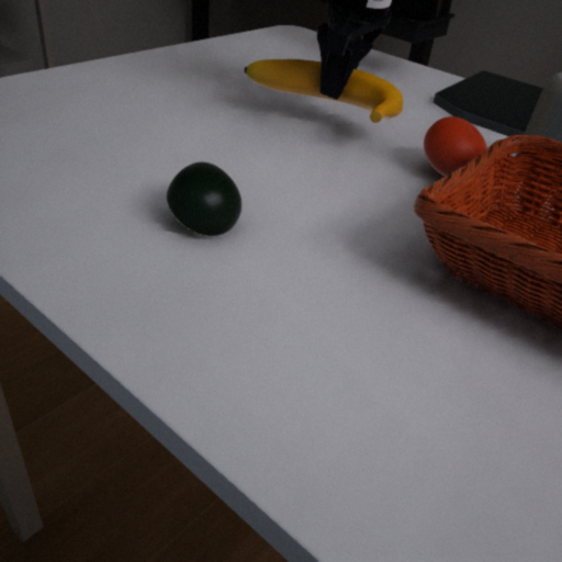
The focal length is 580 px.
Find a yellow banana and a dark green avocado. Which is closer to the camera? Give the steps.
Yellow banana: at (377, 101), depth ≈ 59.0 cm
Dark green avocado: at (192, 189), depth ≈ 43.6 cm
Compare the depths: 43.6 < 59.0
Closer: dark green avocado
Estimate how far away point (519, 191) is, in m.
0.517
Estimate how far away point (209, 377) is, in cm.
33.8
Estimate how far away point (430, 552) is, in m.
0.264
